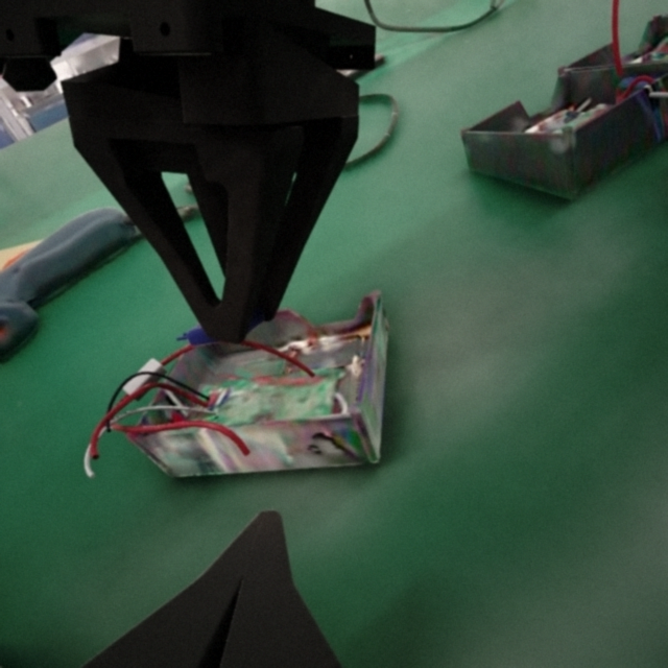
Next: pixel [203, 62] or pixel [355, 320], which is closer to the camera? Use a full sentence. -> Between pixel [355, 320] and pixel [203, 62], the nearer to the camera turns out to be pixel [203, 62].
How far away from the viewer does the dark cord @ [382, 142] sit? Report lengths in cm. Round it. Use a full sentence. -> The depth of the dark cord @ [382, 142] is 39 cm.
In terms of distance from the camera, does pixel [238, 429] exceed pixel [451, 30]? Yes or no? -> no
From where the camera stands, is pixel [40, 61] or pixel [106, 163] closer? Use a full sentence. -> Of pixel [40, 61] and pixel [106, 163], the shallower in depth is pixel [106, 163].
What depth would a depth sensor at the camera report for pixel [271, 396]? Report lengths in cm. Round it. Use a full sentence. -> Pixel [271, 396] is at a depth of 21 cm.
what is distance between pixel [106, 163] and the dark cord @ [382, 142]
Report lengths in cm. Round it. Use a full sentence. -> The distance from pixel [106, 163] to the dark cord @ [382, 142] is 28 cm.
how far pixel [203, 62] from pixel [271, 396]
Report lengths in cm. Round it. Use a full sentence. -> distance from pixel [203, 62] to pixel [271, 396] is roughly 13 cm
